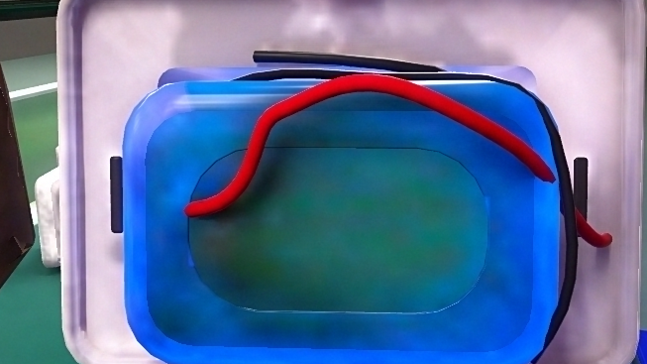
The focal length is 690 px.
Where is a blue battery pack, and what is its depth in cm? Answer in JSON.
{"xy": [235, 192], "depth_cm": 8.5}
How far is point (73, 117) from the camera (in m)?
0.111
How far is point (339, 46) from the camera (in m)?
0.110
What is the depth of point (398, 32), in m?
0.109
